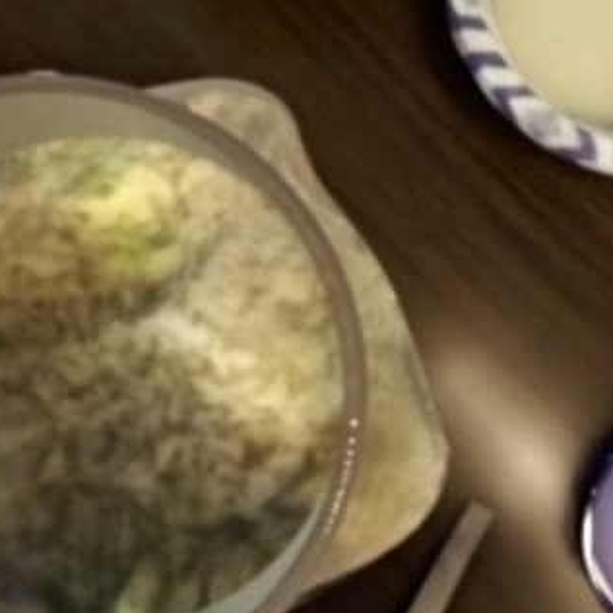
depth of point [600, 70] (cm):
22.2
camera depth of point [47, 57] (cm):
25.1
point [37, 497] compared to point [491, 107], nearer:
point [37, 497]
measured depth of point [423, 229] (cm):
23.0
